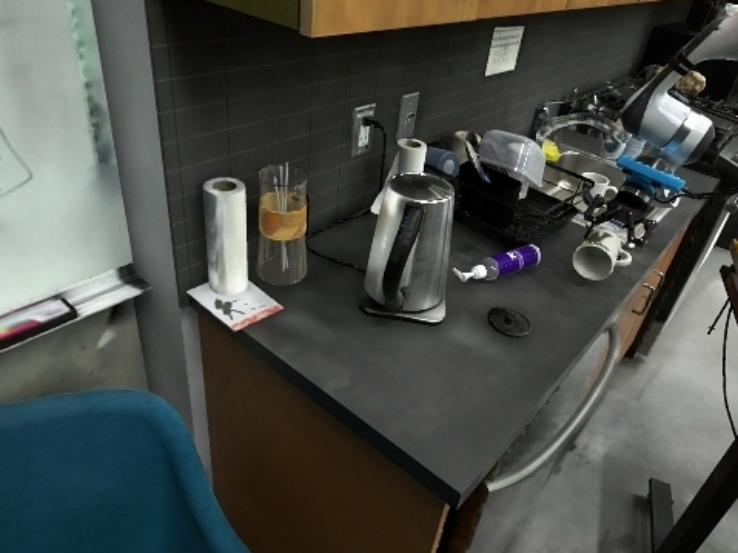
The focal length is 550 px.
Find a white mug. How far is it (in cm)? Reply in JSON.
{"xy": [584, 261], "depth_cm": 118.2}
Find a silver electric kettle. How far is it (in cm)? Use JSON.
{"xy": [422, 256], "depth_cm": 94.4}
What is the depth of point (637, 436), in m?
1.988
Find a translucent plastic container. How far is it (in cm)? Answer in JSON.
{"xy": [529, 151], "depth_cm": 131.6}
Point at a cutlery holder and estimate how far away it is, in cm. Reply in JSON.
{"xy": [504, 184], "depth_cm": 125.0}
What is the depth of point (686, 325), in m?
2.611
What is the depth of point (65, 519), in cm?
92.0
